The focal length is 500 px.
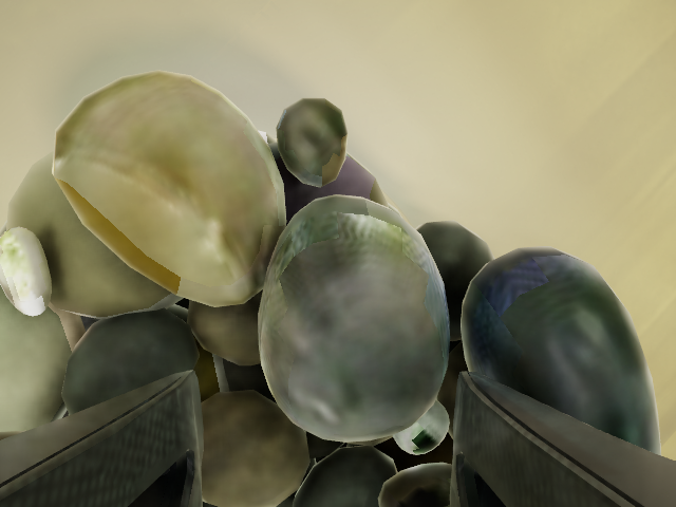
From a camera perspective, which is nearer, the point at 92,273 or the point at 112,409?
the point at 112,409

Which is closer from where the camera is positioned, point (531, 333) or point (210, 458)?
point (531, 333)

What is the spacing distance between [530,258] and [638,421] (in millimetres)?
30

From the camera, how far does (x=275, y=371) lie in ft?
0.27

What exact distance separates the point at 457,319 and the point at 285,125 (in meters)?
0.06

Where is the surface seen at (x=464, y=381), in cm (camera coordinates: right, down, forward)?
(1.8, 1.8, 7.1)

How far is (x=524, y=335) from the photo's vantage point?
3.16 inches

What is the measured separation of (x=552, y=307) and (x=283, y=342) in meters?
0.04

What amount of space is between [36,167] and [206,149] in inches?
1.76

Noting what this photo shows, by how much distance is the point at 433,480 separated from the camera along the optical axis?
89 millimetres

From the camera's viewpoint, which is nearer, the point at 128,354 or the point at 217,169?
the point at 217,169

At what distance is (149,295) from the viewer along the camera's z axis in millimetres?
101

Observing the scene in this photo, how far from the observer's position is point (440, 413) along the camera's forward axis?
108 mm

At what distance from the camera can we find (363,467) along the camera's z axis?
0.12 metres

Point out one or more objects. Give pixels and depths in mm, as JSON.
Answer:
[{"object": "small white pebble", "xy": [23, 248], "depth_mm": 88}, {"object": "round grey pebble", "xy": [339, 284], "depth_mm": 75}, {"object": "tan pebble", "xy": [194, 238], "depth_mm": 79}]

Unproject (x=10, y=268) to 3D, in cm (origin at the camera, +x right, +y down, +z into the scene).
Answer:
(-5.7, 0.3, 8.7)

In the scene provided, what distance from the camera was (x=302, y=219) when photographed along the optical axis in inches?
3.16

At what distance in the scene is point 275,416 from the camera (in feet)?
0.36
